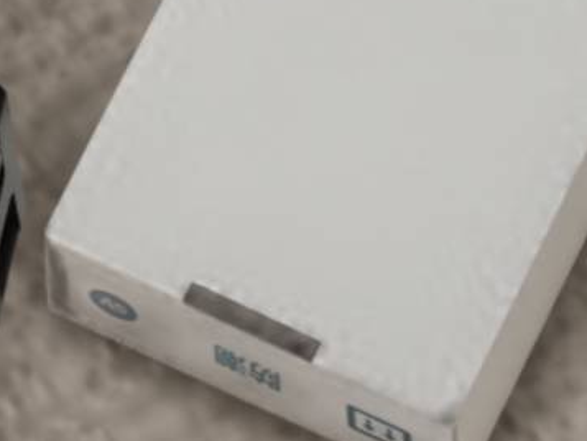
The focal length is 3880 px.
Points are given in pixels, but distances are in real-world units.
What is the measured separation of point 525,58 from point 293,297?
68mm

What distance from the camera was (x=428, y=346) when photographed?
2.456ft

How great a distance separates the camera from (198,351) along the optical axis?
776 mm

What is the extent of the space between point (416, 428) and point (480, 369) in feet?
0.059

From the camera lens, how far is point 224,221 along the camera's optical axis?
2.500 feet

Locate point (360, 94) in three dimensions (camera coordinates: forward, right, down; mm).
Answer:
(771, 13, -25)

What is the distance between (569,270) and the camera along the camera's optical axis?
31.22 inches

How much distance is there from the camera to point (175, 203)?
76.4cm

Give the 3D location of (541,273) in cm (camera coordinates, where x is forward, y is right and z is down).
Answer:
(76.7, 4.9, 1.1)

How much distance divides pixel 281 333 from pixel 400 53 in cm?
6.4

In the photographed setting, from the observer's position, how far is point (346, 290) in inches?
29.70

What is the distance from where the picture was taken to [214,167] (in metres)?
0.767

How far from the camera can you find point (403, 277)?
755mm

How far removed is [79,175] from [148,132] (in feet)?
0.053

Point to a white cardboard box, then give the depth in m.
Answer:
[351,265], 0.756 m
